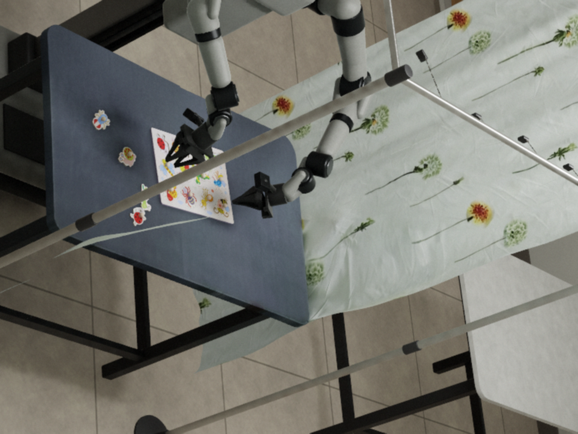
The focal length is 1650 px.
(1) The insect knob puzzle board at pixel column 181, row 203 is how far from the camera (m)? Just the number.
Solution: 4.38
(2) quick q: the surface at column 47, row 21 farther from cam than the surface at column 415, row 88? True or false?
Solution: True
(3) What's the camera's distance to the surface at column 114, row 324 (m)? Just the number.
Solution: 5.17
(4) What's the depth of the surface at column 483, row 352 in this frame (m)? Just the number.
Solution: 5.42
